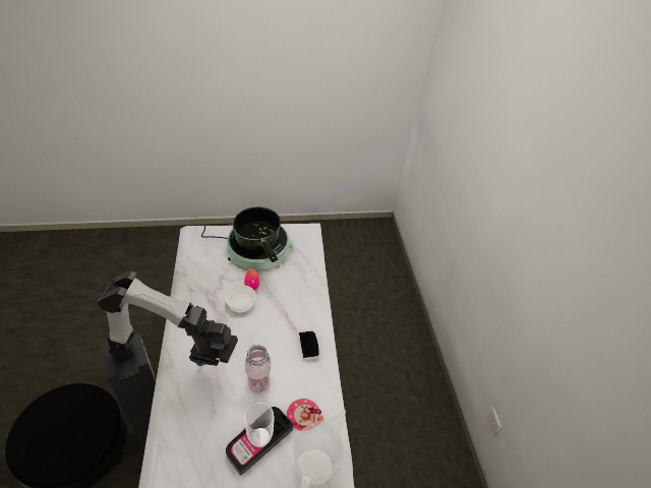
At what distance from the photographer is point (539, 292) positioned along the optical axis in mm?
1689

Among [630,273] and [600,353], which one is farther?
[600,353]

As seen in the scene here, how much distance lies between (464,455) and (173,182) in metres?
2.245

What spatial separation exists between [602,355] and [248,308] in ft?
4.008

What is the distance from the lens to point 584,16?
4.607 feet

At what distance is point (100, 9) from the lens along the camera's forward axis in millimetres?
2206

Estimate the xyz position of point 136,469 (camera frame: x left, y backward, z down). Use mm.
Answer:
(843, -2121, 1006)

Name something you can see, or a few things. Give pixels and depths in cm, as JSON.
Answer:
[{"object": "clear bottle", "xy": [258, 362], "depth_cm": 152.9}, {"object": "measuring cup", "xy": [262, 413], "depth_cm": 148.2}, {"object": "white bowl", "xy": [239, 298], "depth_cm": 193.8}, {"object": "black saucepan", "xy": [263, 242], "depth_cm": 195.1}, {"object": "translucent plastic measuring jug", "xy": [312, 451], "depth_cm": 153.4}]

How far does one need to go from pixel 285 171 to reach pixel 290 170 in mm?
33

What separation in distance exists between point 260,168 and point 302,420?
5.818 feet

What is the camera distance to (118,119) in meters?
2.611

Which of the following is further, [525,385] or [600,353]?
[525,385]

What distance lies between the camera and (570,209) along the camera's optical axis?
150.6 centimetres

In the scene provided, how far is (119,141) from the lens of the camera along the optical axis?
106.71 inches

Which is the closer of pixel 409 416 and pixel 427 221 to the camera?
pixel 409 416

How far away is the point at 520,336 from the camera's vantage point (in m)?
1.826

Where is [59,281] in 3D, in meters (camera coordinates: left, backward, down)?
(1.574, -2.809, 0.220)

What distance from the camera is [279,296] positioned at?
6.439 ft
